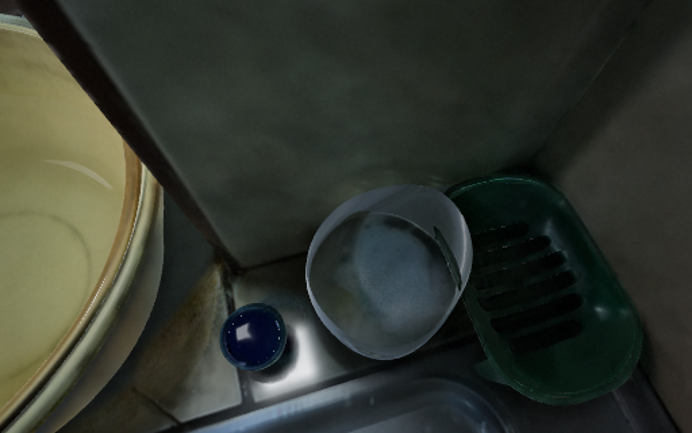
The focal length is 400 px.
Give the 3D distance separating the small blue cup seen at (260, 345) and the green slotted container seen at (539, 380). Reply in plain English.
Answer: Looks like 0.176 metres.
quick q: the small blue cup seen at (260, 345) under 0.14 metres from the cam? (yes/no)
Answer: No
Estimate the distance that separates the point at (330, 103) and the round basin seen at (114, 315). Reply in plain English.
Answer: It comes to 0.140 metres.
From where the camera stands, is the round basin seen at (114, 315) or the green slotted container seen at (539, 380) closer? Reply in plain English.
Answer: Closer: the round basin
